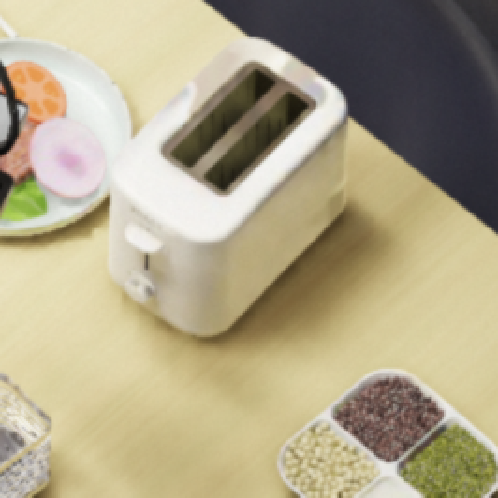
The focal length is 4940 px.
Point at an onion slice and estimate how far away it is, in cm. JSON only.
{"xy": [77, 161], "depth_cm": 450.4}
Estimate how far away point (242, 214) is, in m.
4.29
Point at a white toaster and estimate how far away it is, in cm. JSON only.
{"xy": [205, 163], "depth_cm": 432.2}
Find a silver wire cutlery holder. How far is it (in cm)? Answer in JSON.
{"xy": [38, 463], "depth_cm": 428.1}
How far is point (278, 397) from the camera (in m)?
4.37
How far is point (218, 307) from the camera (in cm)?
436.1
